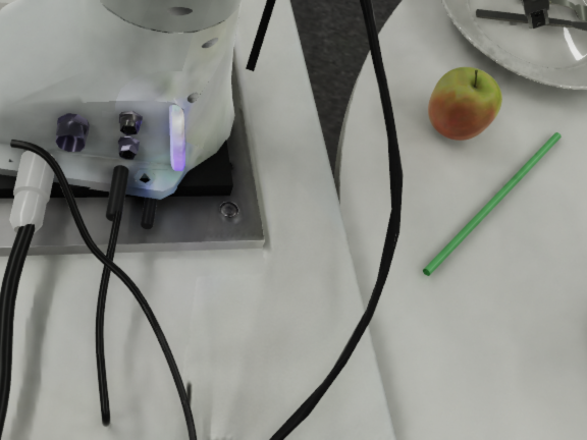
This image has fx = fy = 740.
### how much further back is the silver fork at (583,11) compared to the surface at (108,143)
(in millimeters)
346 mm farther.

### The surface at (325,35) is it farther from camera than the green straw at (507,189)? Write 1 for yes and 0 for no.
1

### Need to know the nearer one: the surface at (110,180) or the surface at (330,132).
Should be the surface at (110,180).

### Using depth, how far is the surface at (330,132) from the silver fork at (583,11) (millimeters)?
Around 839 mm.

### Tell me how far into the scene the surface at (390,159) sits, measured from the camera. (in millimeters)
It's about 433 mm away.

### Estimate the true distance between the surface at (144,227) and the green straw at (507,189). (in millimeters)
Roughly 369 mm in a straight line.

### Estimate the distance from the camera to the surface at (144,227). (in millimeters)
566 mm from the camera.

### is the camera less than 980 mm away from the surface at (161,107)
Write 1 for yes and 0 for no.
1

